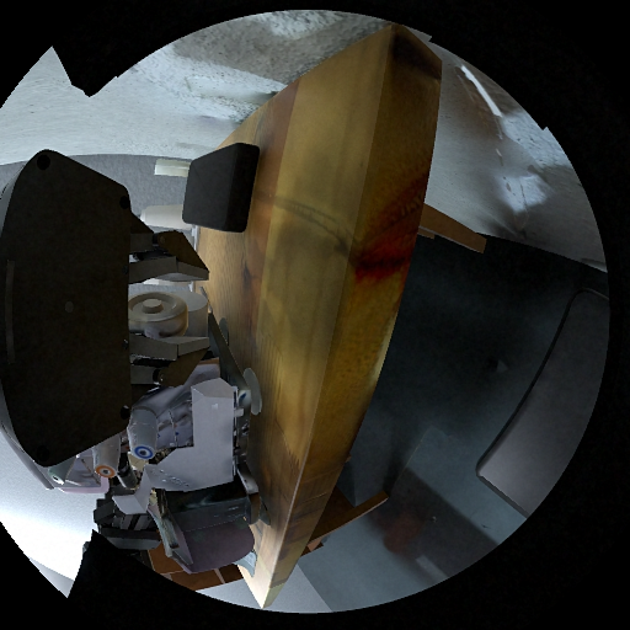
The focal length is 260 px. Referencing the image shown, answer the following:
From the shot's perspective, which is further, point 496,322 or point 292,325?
point 496,322

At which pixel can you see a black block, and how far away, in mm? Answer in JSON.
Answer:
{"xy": [230, 182], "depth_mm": 190}

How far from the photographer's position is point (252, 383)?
20.1 cm

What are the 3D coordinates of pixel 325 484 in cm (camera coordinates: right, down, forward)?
(0.8, 13.3, 17.4)

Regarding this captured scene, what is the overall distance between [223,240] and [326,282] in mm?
213

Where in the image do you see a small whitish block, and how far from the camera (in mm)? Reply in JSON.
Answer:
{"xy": [172, 166], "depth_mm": 342}

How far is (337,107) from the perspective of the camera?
0.105m

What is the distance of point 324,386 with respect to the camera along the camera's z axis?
127mm

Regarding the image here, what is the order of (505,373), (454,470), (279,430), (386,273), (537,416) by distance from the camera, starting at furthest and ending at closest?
(454,470) → (505,373) → (537,416) → (279,430) → (386,273)

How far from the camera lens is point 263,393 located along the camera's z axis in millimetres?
194

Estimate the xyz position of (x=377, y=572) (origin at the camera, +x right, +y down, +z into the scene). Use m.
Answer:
(0.410, 1.702, 1.070)

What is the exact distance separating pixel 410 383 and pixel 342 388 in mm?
976

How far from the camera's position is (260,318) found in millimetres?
191

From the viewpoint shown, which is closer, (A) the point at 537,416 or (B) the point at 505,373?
(A) the point at 537,416

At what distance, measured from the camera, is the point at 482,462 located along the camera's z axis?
521 mm

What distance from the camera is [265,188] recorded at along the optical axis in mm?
181

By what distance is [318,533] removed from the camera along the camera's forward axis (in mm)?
838

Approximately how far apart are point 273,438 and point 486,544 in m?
1.184

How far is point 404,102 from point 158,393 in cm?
22.3
